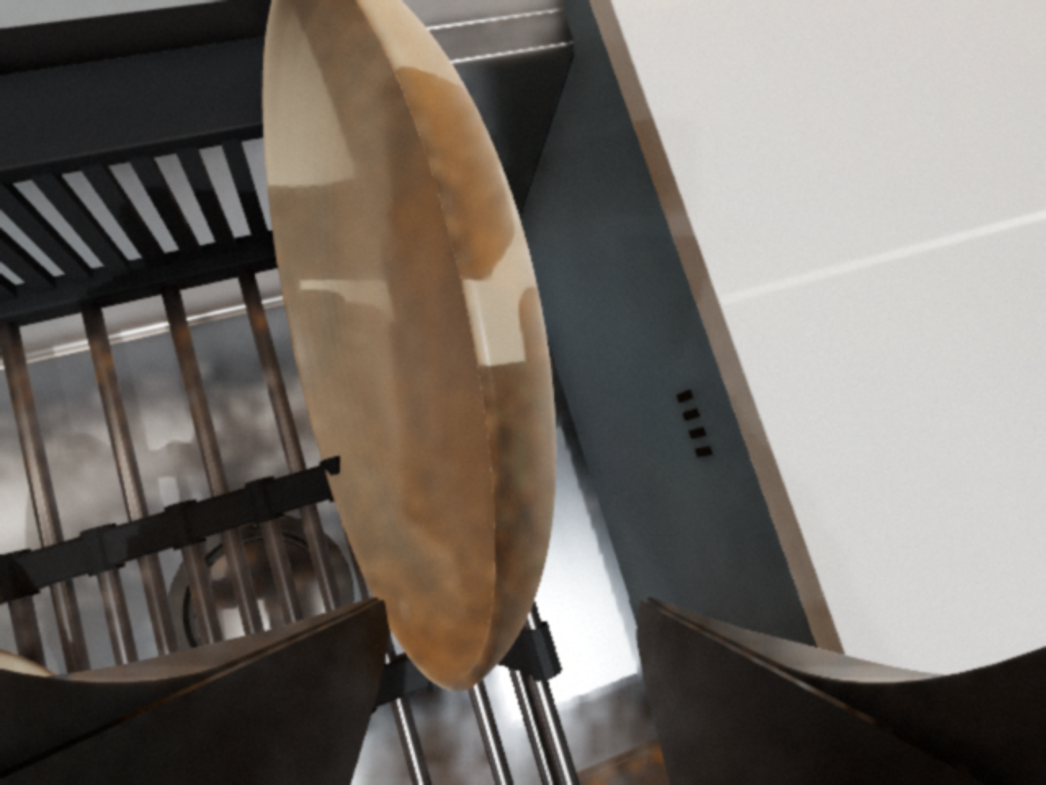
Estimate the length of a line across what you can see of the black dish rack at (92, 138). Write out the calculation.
Physical span ≈ 18.5 cm
Edge pixels: (100, 60), (172, 547)
Apparent span = √((172 − 100)² + (547 − 60)²) = 492 px
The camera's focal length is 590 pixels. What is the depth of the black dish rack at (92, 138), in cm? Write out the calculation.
Distance = focal length × physical span / apparent span = 590 × 18.5 / 492 = 22.2 cm
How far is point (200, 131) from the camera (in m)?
0.215
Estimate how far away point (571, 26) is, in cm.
25.5
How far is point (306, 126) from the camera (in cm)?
20.3
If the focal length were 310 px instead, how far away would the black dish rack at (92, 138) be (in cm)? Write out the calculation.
Distance = focal length × physical span / apparent span = 310 × 18.5 / 492 = 11.7 cm
